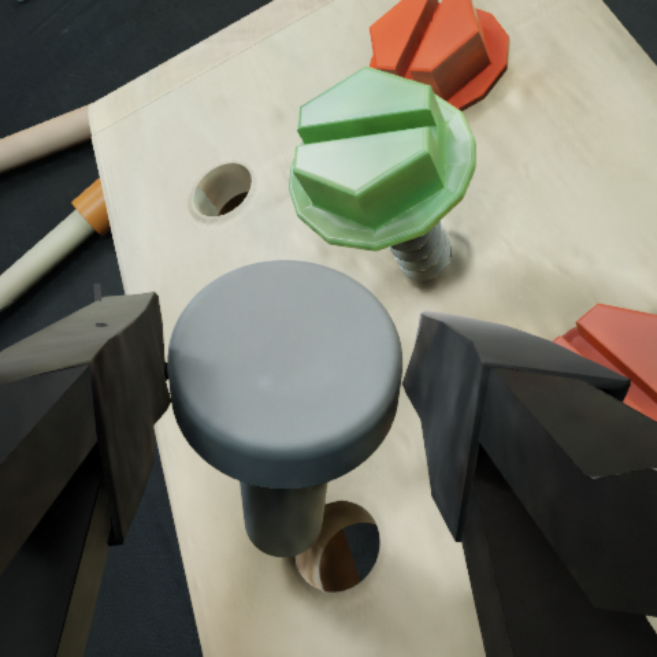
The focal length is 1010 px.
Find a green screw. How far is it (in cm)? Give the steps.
Location: (423, 159)
Edge pixels: (356, 248), (404, 78)
Size in pixels = sqrt((404 - 356)**2 + (248 - 78)**2) = 177 px
True size ~ 3.0 cm
Depth = focal length * true size / size in pixels = 1010 * 3.0 / 177 = 17.1 cm
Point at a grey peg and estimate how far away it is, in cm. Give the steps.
Location: (267, 371)
Edge pixels: (175, 325), (369, 456)
Size in pixels = sqrt((369 - 175)**2 + (456 - 325)**2) = 234 px
True size ~ 3.2 cm
Depth = focal length * true size / size in pixels = 1010 * 3.2 / 234 = 13.8 cm
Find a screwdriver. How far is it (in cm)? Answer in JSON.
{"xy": [96, 218], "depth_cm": 42.8}
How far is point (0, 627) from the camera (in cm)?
10.4
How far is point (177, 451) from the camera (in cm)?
20.7
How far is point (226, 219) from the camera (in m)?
0.24
